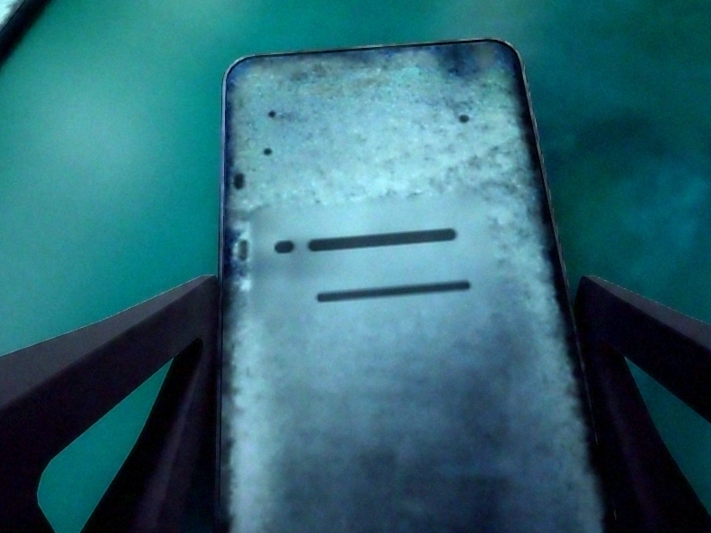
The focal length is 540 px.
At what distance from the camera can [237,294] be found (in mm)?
120

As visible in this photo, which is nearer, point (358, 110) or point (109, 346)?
point (109, 346)

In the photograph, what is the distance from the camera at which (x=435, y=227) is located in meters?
0.123

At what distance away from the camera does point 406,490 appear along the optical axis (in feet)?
0.344

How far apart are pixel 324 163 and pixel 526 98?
53mm

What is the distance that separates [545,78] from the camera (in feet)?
0.577

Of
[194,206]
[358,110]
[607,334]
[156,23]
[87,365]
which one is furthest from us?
[156,23]

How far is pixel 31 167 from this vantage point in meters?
0.168

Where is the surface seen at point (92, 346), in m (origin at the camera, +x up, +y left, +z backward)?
(-0.011, 0.035, -0.075)

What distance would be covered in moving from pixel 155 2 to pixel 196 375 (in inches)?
5.73

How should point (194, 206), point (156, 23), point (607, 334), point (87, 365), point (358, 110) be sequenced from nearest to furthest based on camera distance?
point (87, 365), point (607, 334), point (358, 110), point (194, 206), point (156, 23)

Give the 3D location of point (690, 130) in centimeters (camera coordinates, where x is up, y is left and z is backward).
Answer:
(4.4, -10.8, -16.7)

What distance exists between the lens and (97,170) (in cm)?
16.7

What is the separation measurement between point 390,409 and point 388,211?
4.4cm

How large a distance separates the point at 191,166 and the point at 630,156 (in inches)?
5.34

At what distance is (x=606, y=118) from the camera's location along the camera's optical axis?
0.169m

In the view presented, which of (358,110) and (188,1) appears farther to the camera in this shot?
(188,1)

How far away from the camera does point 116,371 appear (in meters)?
0.079

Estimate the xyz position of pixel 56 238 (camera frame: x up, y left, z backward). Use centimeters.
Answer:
(0.8, 8.4, -15.9)

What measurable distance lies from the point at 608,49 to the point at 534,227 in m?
0.100

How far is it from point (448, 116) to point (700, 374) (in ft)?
0.276

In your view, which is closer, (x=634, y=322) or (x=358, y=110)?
(x=634, y=322)

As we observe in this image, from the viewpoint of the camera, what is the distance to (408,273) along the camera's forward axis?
119 mm
